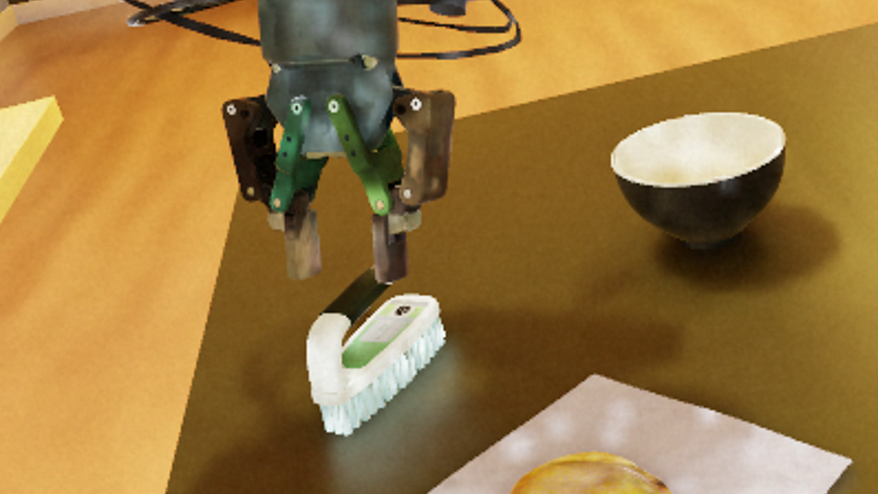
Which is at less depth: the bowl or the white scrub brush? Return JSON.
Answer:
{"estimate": "white scrub brush"}
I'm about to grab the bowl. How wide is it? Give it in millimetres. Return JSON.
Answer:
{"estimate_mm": 103}
